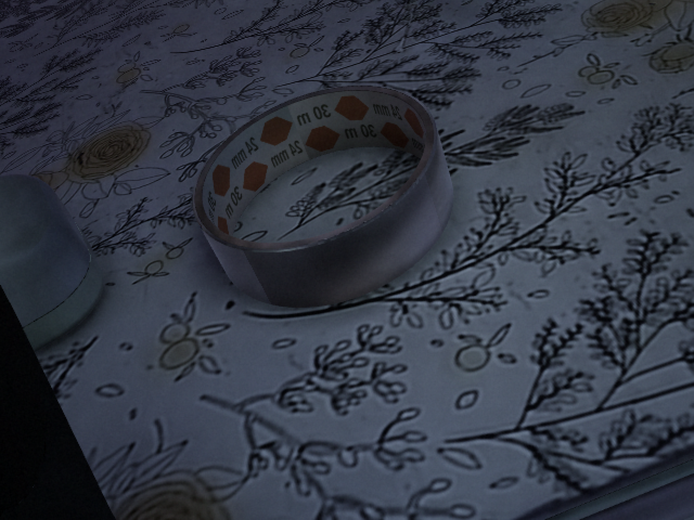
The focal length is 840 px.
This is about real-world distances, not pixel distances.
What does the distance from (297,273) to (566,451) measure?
3.66 inches

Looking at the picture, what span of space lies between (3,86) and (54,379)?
24.1 centimetres

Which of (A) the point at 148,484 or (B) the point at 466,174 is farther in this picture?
(B) the point at 466,174

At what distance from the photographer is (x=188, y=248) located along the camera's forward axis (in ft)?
0.987

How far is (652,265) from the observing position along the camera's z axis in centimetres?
23.3

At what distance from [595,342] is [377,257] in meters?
0.067

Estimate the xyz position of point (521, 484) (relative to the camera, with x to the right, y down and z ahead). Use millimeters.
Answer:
(41, 53, 199)

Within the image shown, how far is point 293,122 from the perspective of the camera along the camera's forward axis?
305 mm

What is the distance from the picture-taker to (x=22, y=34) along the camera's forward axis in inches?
19.61

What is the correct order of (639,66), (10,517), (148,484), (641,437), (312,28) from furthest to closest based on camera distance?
(312,28), (639,66), (148,484), (641,437), (10,517)

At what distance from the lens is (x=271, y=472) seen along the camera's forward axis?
22.2 cm

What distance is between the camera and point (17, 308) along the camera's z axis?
269 mm

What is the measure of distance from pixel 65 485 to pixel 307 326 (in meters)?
0.160

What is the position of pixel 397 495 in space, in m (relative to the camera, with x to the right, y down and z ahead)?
(0.012, 0.058, 0.206)

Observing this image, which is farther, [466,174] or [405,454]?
[466,174]

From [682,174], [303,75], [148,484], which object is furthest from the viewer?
[303,75]

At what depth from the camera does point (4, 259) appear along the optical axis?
0.864 ft

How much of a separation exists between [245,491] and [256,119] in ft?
0.449

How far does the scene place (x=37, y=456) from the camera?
0.301 ft

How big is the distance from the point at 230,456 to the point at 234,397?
20mm

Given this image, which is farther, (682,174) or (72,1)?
(72,1)

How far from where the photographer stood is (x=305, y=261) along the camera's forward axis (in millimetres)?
246

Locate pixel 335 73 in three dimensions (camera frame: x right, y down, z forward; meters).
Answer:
(-0.005, -0.080, 0.358)
